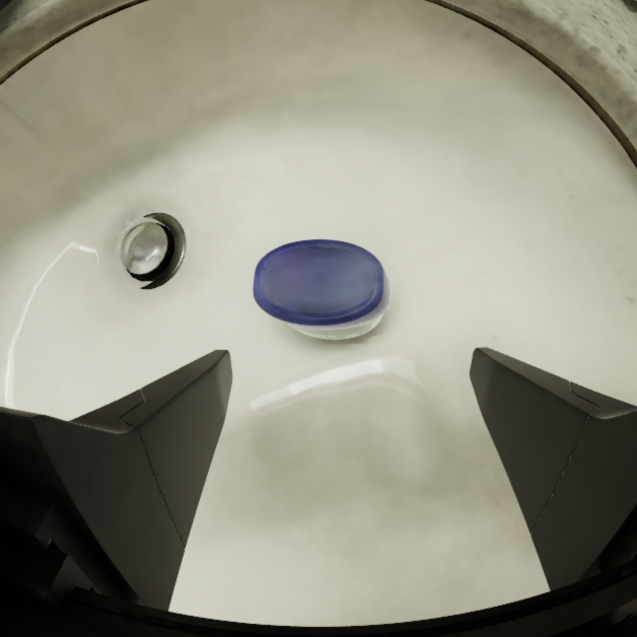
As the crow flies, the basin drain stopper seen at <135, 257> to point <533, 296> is 8.9 inches.
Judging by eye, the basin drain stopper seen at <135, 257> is 8.5 inches from the camera.
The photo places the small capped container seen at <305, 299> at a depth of 5.7 inches.
